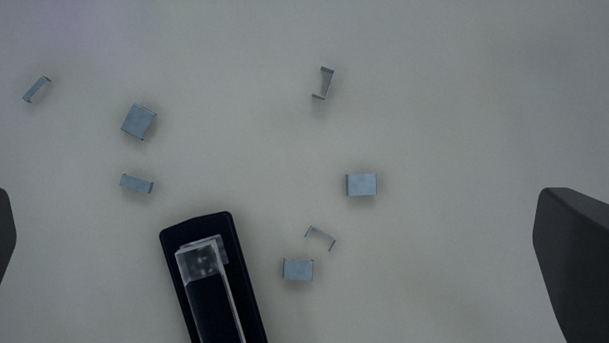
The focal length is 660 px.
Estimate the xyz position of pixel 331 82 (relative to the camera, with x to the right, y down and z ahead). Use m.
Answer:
(0.011, -0.038, 0.283)

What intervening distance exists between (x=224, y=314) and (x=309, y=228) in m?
0.053

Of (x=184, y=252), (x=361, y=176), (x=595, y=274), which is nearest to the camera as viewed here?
(x=595, y=274)

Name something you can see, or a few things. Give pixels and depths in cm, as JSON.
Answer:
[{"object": "black stapler", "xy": [216, 277], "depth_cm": 26.7}, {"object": "blue-grey u-shaped bracket", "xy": [357, 182], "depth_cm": 28.7}]

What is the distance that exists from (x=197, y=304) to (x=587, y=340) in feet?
0.643

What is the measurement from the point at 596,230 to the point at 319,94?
0.202m

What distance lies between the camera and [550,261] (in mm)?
102

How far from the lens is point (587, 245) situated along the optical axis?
3.56 inches

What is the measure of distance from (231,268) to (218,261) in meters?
0.026

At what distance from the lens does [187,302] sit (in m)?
0.281

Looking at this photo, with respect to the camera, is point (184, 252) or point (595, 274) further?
point (184, 252)

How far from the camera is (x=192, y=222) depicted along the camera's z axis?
28.1 cm

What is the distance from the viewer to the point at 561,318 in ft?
0.324

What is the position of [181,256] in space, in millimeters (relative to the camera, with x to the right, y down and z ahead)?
(-49, 34, 264)

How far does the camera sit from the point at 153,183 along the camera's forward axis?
11.29 inches

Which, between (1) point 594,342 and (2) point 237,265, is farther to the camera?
(2) point 237,265

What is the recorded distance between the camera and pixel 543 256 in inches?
4.15

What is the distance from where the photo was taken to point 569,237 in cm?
9.5
